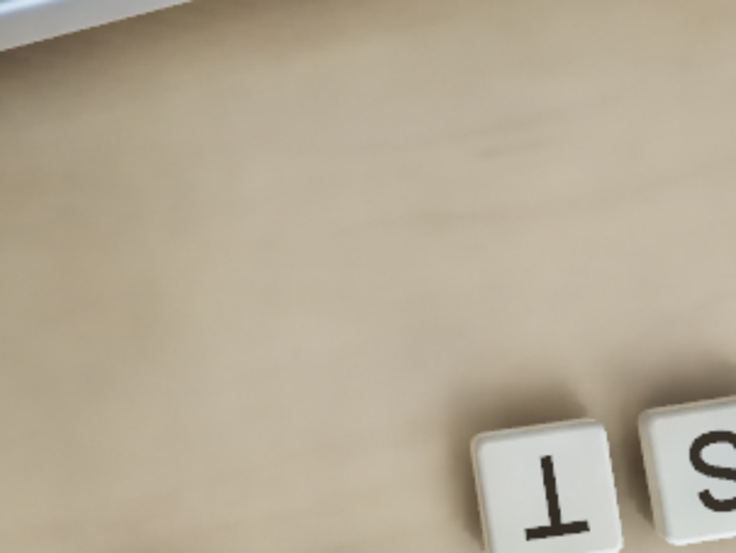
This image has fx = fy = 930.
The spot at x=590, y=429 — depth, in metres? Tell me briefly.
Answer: 0.133 meters from the camera.
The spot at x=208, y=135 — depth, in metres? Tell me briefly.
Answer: 0.135 meters from the camera.
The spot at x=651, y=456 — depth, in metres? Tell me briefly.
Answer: 0.134 meters from the camera.
